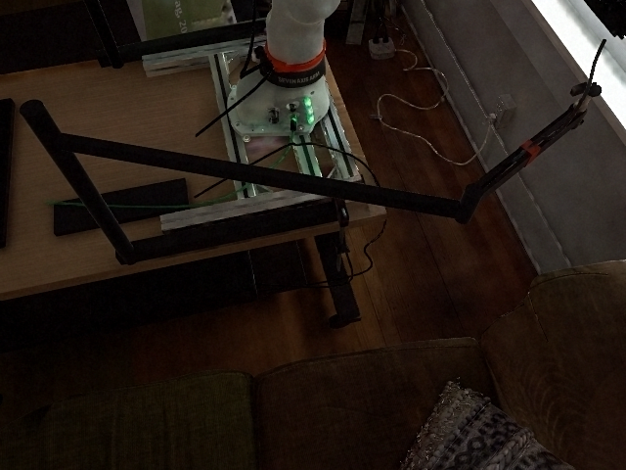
Q1. I want the one farther from the camera, the wall socket located at (504, 113) or the spot at (135, 172).
A1. the wall socket located at (504, 113)

Q2. I want the one farther from the camera, the spot at (122, 364) or the spot at (448, 186).
A2. the spot at (448, 186)

Q3. I want the one farther from the camera, the spot at (98, 404) or the spot at (580, 200).
A3. the spot at (580, 200)

